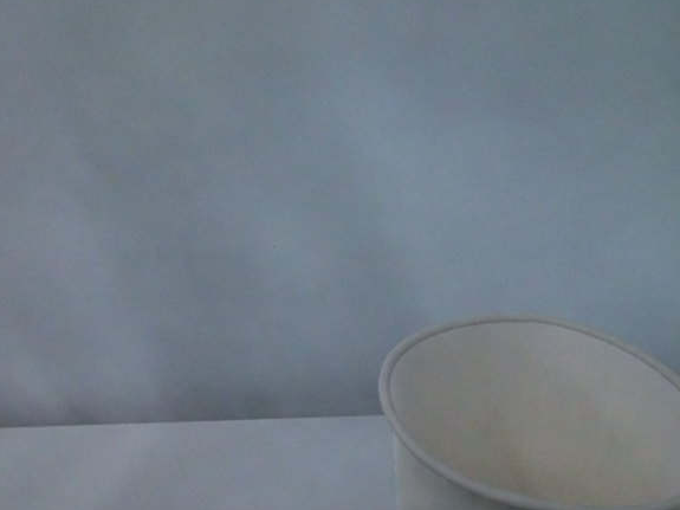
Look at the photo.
- more distant of the spot at pixel (151, 17) / the paper cup at pixel (532, 475): spot at pixel (151, 17)
- the spot at pixel (284, 449) depth value (centimetres): 56.2
- far object the spot at pixel (160, 473) vs the spot at pixel (470, 308): spot at pixel (160, 473)
- the paper cup at pixel (532, 475) distance from the spot at pixel (470, 308) (centimetres): 29.6
- camera range to the spot at pixel (263, 193) (centimetres): 51.3
- the spot at pixel (522, 202) depth (centimetres): 43.4
- depth at the spot at pixel (91, 134) (centimetres): 55.3
